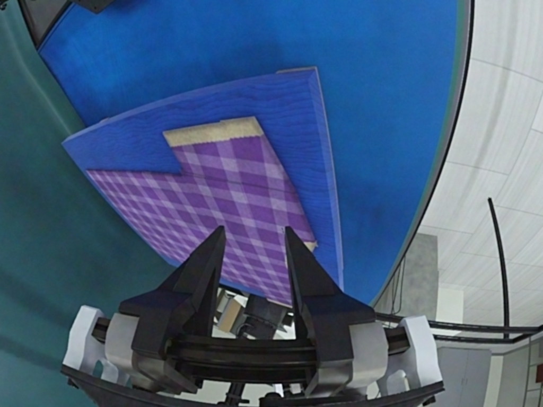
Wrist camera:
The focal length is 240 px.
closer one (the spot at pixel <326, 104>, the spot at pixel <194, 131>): the spot at pixel <194, 131>
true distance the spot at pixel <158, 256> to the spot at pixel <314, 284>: 32.4 inches
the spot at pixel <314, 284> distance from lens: 4.0 inches
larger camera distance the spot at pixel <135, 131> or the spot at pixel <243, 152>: the spot at pixel <135, 131>
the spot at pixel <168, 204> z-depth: 12.0 inches
